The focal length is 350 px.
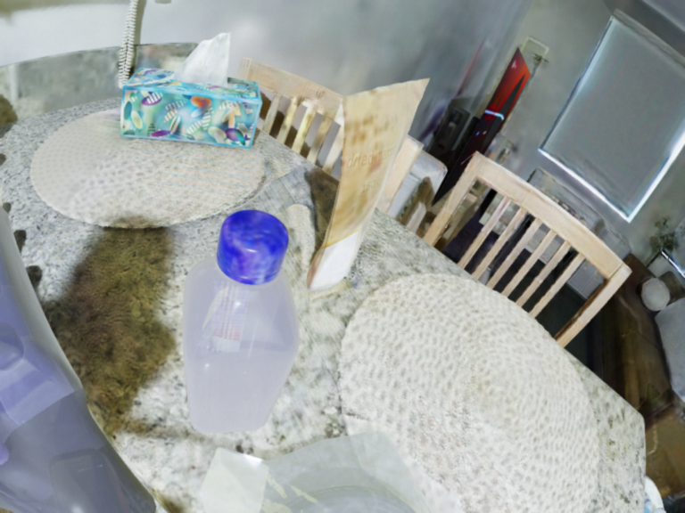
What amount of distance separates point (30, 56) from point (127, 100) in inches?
10.12

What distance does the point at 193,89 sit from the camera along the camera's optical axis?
46.9 centimetres

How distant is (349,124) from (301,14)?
0.828 meters

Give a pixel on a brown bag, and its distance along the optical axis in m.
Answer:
(366, 153), 0.308 m

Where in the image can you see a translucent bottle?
(256, 324)

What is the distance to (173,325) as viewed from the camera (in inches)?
11.34

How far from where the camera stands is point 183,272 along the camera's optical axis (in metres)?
0.336

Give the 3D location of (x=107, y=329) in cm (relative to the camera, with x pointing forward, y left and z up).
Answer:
(25.7, 20.8, -6.4)

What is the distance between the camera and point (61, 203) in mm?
326

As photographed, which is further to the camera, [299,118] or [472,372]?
[299,118]

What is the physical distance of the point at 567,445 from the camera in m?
0.316

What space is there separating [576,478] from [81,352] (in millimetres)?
523

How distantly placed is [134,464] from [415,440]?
234mm

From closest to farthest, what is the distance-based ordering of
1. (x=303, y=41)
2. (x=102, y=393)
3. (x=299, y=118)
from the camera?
(x=102, y=393)
(x=303, y=41)
(x=299, y=118)

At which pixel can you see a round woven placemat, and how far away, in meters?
(485, 443), 0.295 meters

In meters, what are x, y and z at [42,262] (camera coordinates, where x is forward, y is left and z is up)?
(0.269, 0.310, -0.006)

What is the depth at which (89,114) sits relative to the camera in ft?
1.628

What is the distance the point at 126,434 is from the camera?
7.99 inches

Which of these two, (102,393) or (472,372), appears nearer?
(102,393)

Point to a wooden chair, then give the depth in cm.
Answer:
(566, 232), 69.0 cm

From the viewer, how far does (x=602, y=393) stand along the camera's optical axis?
0.413m

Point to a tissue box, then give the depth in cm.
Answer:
[212, 109], 49.0 cm
